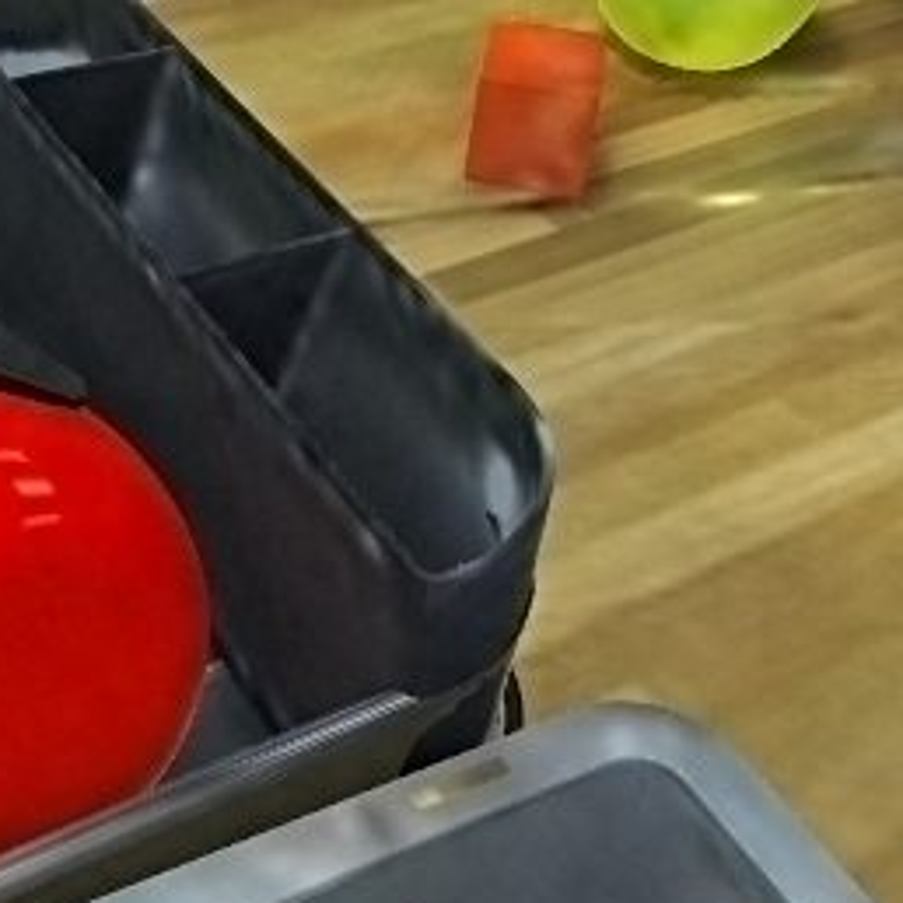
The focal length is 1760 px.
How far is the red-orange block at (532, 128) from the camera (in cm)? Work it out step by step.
True span ≈ 7.0 cm
Opposite edges: (523, 188), (550, 24)
Apparent span = √((550 − 523)² + (188 − 24)²) = 166 px
Distance = focal length × true span / apparent span = 1760 × 7.0 / 166 = 74.2 cm
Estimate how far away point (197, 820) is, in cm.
34.2
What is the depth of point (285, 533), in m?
0.387
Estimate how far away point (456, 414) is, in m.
0.411
